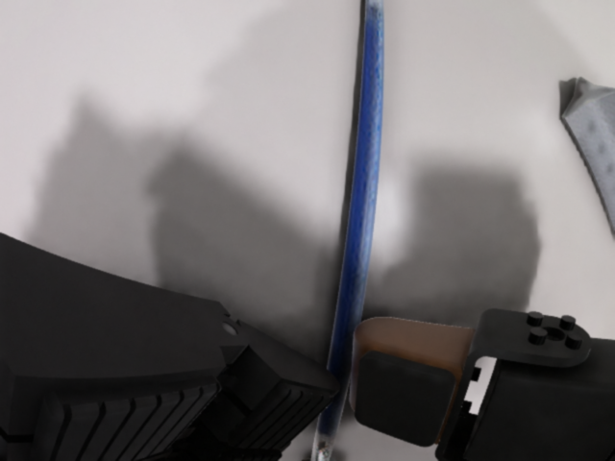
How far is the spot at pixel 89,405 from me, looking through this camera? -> It's roughly 16 millimetres from the lens.
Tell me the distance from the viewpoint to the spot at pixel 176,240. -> Roughly 66 millimetres.
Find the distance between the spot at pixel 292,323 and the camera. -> Depth: 73 millimetres.
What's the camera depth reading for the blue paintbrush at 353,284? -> About 63 millimetres from the camera.
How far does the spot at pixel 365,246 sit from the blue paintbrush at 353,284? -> My estimate is 9 millimetres.
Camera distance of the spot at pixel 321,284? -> 70 millimetres from the camera.
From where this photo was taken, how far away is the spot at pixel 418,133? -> The depth is 62 millimetres.
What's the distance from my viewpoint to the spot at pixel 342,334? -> 66 millimetres.
